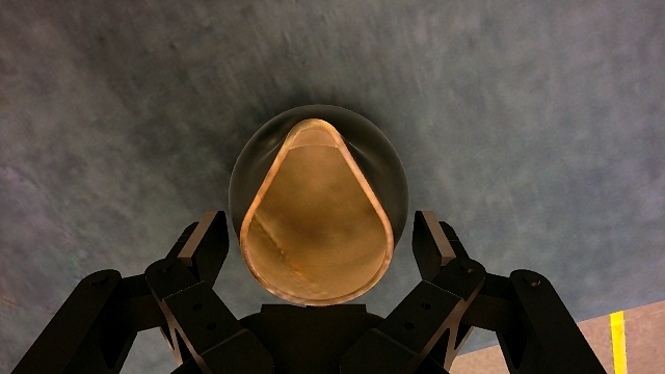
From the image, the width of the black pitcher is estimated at seventy-seven millimetres.
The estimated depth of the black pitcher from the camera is two hundred four millimetres.
